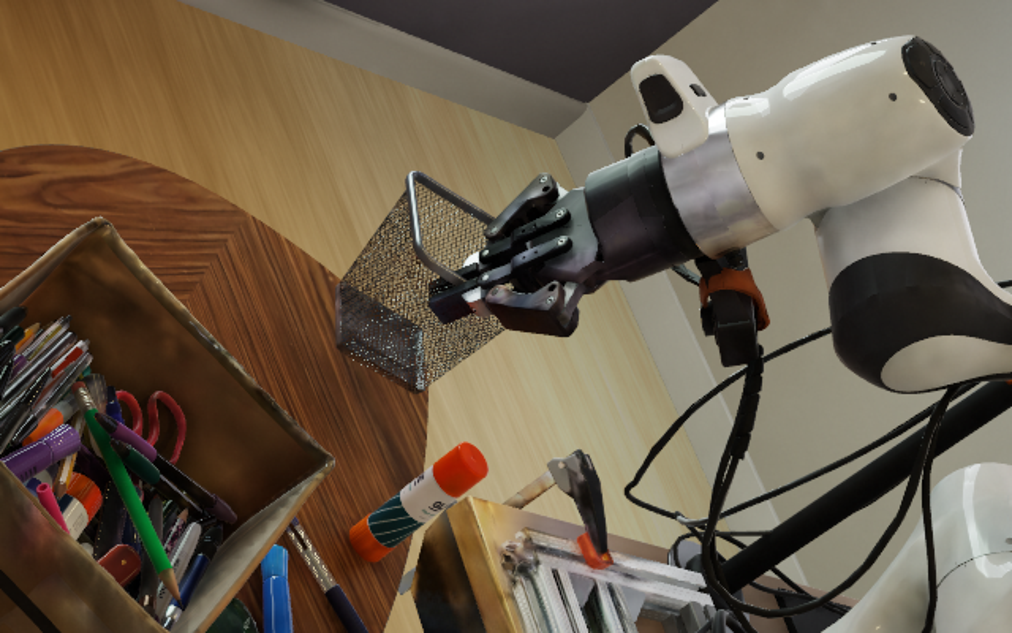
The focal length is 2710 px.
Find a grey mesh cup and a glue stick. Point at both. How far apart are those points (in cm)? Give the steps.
Grey mesh cup: pixel (389, 341), depth ≈ 183.4 cm
Glue stick: pixel (407, 510), depth ≈ 173.1 cm
Gap across the image ≈ 10.8 cm
Depth gap = 183.4 - 173.1 = 10.3 cm
Total distance = √(gap across the image² + depth gap²) = √(10.8² + 10.3²) = 14.9 cm
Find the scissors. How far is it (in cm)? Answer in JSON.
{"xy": [160, 394], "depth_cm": 159.3}
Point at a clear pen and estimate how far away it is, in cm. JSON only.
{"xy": [24, 426], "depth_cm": 146.4}
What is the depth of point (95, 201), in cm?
177.1
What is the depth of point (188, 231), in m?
1.832
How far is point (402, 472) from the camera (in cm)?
185.1
